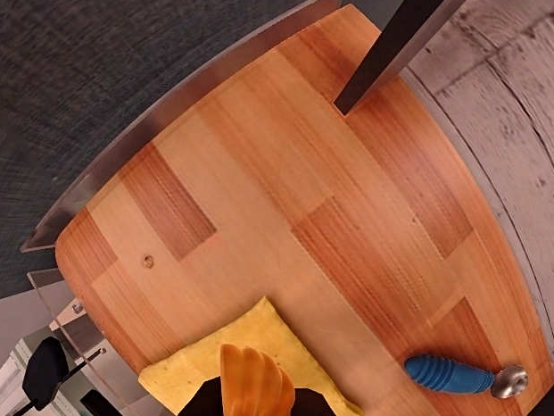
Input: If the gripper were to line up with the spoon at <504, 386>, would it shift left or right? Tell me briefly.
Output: The spoon at <504, 386> is positioned to the gripper's right.
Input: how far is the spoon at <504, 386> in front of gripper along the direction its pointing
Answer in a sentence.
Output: The forward distance from the fingertips along the approach axis to the spoon at <504, 386> is 4.9cm.
